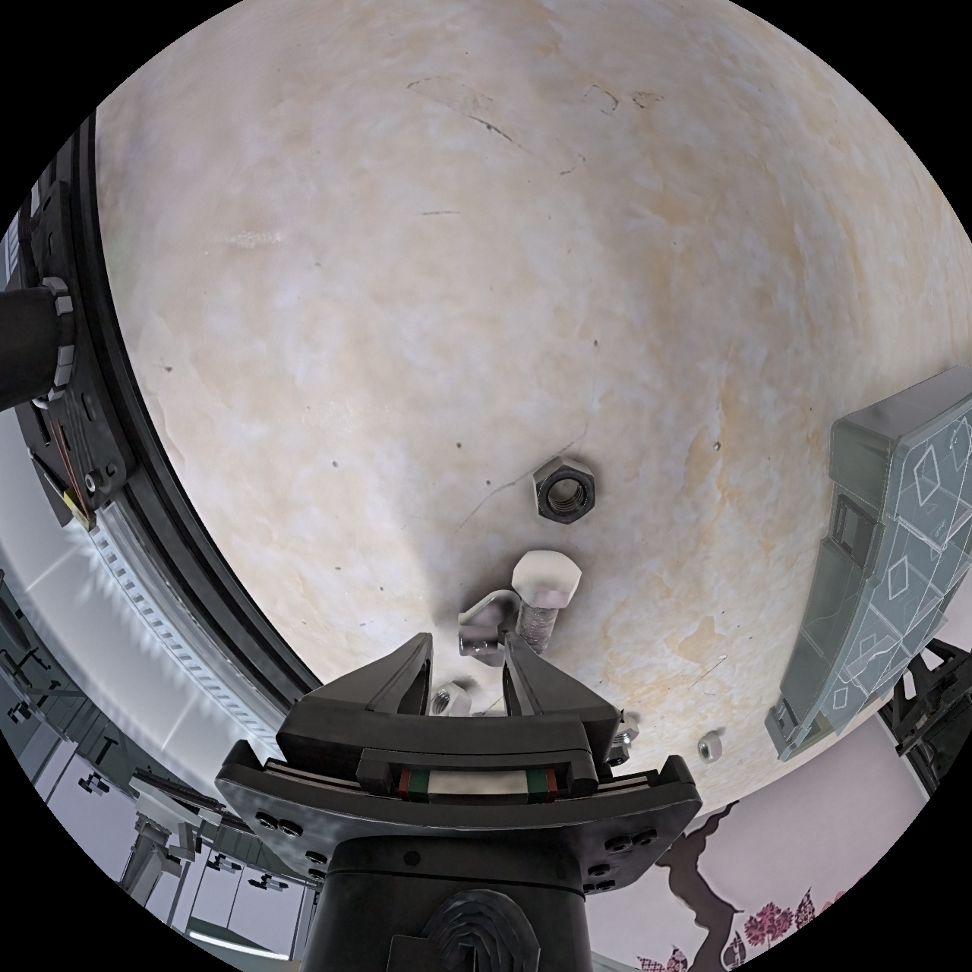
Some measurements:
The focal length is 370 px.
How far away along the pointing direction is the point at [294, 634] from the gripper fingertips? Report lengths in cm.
1.9
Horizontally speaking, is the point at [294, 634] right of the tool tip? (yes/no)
No.
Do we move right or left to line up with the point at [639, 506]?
right
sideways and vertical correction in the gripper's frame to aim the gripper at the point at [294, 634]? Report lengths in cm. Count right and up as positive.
[-9.4, -1.4]
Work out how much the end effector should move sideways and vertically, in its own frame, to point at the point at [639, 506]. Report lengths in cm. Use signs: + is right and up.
[6.9, 6.1]
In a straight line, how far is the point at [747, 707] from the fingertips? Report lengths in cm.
25.8
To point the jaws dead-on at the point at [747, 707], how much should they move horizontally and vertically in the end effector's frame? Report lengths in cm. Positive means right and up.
[22.3, -12.5]
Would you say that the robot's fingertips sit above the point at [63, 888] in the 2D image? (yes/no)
Yes.
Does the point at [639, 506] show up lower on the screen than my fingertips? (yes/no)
No.
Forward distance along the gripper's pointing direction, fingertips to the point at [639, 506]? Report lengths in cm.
0.6
